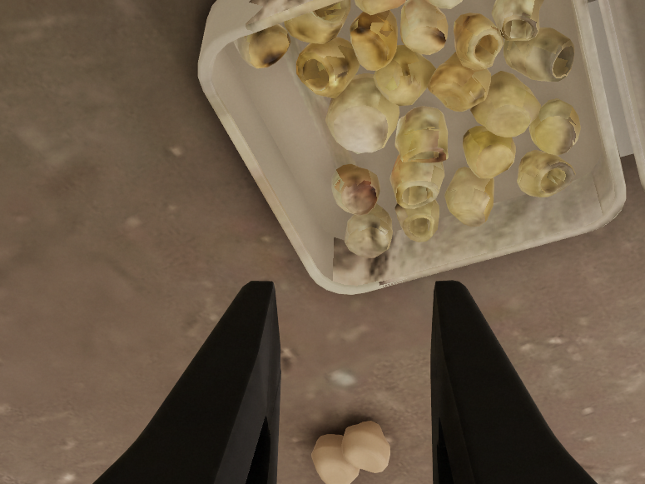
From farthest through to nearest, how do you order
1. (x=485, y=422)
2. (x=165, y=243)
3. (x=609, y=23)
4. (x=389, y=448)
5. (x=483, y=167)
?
(x=389, y=448)
(x=165, y=243)
(x=483, y=167)
(x=609, y=23)
(x=485, y=422)

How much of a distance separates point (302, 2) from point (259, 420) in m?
0.073

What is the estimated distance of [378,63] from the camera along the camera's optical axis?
0.548 ft

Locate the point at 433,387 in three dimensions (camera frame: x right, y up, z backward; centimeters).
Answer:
(1.3, -1.7, -12.1)

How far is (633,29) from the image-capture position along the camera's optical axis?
156 millimetres

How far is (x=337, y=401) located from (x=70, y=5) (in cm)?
10.8

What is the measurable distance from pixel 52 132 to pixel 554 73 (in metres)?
0.088

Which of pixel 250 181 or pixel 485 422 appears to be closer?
pixel 485 422

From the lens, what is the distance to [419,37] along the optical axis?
0.163 m

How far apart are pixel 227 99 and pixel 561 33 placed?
0.177ft

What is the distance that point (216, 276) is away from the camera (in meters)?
0.214

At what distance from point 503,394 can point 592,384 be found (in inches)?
5.83

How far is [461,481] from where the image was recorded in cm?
9.1

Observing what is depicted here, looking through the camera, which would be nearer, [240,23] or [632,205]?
[240,23]

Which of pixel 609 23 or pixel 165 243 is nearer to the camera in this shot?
pixel 609 23

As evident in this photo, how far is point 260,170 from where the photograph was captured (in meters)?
0.177

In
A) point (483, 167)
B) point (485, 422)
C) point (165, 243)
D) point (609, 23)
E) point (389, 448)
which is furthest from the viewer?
point (389, 448)

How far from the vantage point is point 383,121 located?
0.569ft

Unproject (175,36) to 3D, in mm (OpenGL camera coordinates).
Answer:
(-24, 34, -177)

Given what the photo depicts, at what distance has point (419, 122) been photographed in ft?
0.582

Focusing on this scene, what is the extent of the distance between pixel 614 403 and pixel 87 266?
0.390ft

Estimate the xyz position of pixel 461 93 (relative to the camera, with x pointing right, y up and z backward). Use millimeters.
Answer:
(22, 24, -169)

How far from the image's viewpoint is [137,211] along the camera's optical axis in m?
0.203
